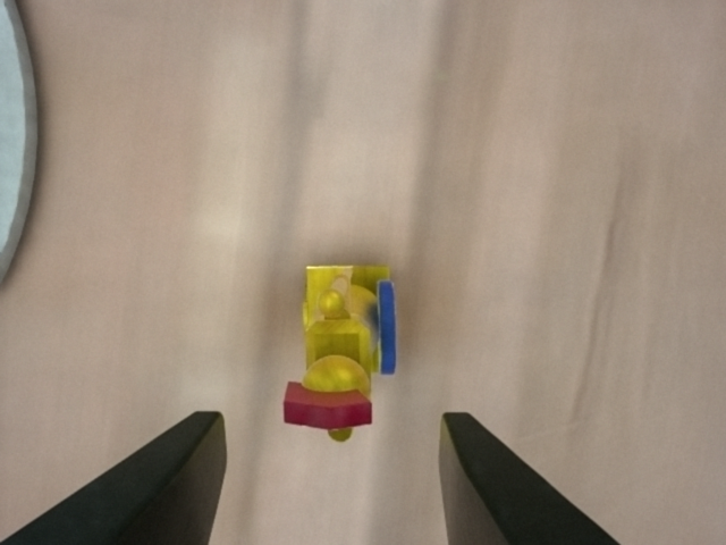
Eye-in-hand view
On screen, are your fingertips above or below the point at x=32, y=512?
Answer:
Above
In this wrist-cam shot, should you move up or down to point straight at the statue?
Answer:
Up
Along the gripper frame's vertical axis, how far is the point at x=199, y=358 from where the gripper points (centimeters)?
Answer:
Down: 2.9 cm
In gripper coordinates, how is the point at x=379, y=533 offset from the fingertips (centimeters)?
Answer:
Right: 1.1 cm / down: 9.1 cm / forward: 6.5 cm
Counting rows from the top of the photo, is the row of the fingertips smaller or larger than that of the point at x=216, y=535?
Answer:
Smaller
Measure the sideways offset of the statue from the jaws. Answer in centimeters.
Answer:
Right: 0.4 cm
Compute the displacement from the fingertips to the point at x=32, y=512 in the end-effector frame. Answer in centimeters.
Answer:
Left: 11.5 cm / down: 8.4 cm / forward: 6.7 cm
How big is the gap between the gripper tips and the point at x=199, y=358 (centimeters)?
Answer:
10.1 cm
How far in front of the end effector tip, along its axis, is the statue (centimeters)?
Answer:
1.3 cm
